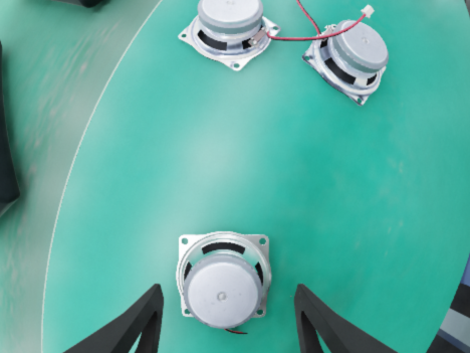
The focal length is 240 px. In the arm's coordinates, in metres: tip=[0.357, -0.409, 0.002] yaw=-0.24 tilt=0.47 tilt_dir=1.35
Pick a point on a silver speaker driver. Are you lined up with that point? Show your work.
Silver speaker driver: pixel (230, 32)
Spot straight below the gripper: (229, 290)
Gap right in the image ≈ 0.002 m
Gap up in the image ≈ 0.165 m
Image right, in the arm's axes = (cos(yaw), sin(yaw)) = (cos(-0.24), sin(-0.24)) = (0.971, -0.238)
Image up, in the arm's axes = (-sin(yaw), cos(yaw)) = (0.238, 0.971)
Move = gap right · image right + gap up · image up = 0.002 · (0.971, -0.238) + 0.165 · (0.238, 0.971) = (0.041, 0.160) m
Target = tip + move = (0.357, -0.409) + (0.041, 0.160) = (0.398, -0.249) m
Distance to move = √(0.041² + 0.160²) = 0.165 m
Lined up (within 0.02 m)? 0.165 ≥ 0.02, so no
